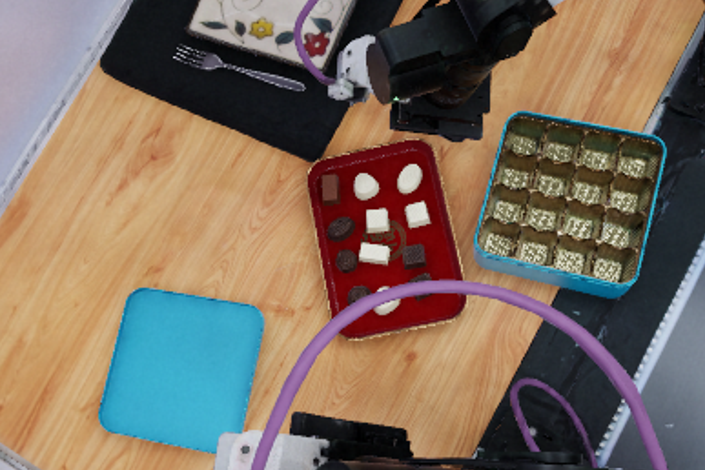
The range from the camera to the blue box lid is 99.1 cm.
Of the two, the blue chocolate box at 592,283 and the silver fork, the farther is the silver fork.
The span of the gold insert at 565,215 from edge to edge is 17.6 cm.
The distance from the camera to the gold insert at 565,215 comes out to 91.5 cm.
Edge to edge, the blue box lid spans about 18.9 cm.
